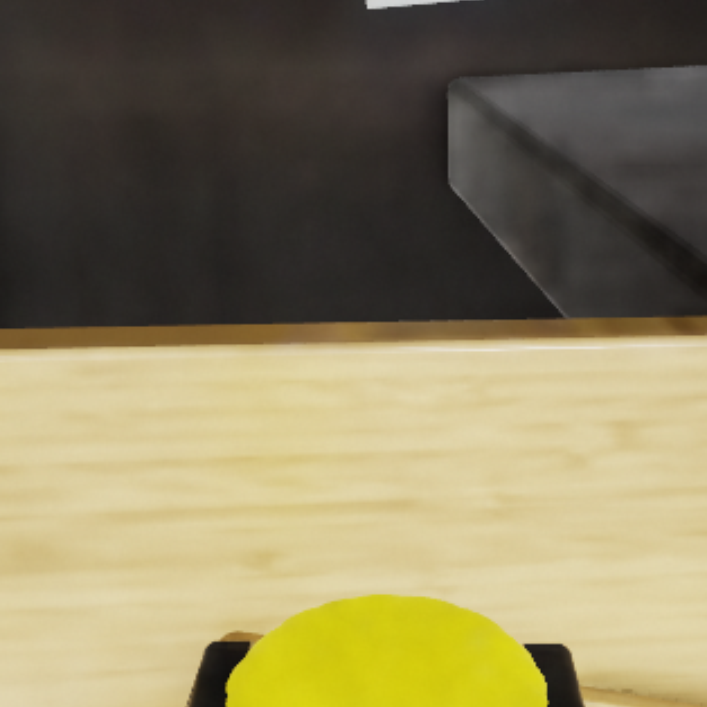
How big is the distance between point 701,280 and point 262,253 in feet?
2.08

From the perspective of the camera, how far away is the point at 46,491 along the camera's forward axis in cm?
30.8

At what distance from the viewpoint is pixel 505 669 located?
158 mm

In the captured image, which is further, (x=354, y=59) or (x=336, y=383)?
(x=354, y=59)

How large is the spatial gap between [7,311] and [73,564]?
2.841 ft

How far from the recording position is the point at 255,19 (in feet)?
3.53

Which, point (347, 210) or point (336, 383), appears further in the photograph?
point (347, 210)

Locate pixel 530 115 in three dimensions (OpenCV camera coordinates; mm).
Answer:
(132, -177, 932)

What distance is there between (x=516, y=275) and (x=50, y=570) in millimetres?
916

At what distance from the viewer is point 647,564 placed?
33.7 cm

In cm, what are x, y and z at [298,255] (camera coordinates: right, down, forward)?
(-5.1, -9.0, 115.7)

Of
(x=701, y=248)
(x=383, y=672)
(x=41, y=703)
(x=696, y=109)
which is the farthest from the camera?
(x=696, y=109)

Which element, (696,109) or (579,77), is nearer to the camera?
(696,109)

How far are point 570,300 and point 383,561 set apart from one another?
47.7 cm

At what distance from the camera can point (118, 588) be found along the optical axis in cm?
32.0

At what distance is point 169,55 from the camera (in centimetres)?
107.8

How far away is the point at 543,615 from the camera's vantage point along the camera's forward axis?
0.34 m

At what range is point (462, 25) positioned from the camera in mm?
1100

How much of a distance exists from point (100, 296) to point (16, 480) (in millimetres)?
859

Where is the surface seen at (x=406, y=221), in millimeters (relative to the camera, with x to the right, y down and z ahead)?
(49, -122, 1159)

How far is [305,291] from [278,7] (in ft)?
0.83

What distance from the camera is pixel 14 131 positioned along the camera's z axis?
108.6cm

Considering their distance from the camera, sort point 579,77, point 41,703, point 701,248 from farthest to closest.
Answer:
1. point 579,77
2. point 701,248
3. point 41,703
